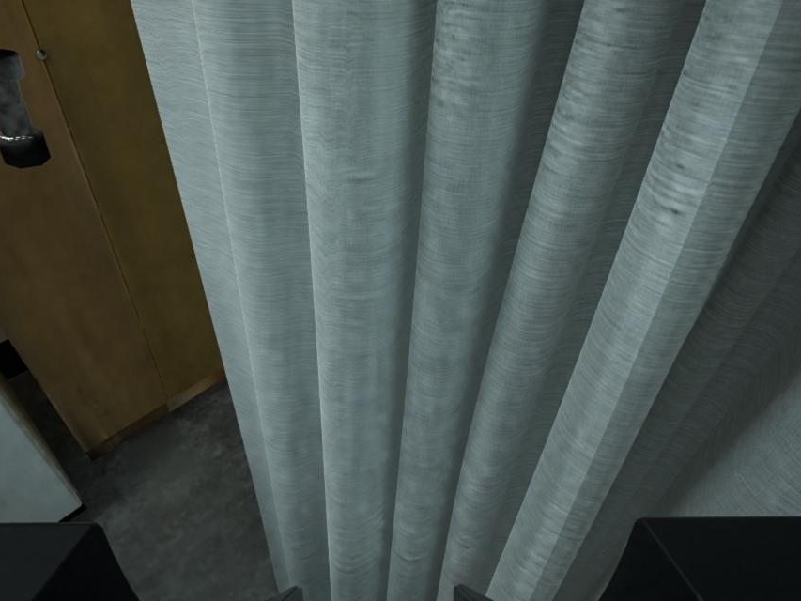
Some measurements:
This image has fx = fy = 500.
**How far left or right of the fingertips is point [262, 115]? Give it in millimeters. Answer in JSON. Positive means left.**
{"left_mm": 95}

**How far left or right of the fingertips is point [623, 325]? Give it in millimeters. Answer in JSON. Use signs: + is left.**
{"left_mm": -118}

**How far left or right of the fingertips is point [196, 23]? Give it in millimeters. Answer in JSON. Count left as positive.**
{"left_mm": 141}

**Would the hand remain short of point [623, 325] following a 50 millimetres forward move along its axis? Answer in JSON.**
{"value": true}

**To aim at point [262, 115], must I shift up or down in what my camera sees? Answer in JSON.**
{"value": "up"}

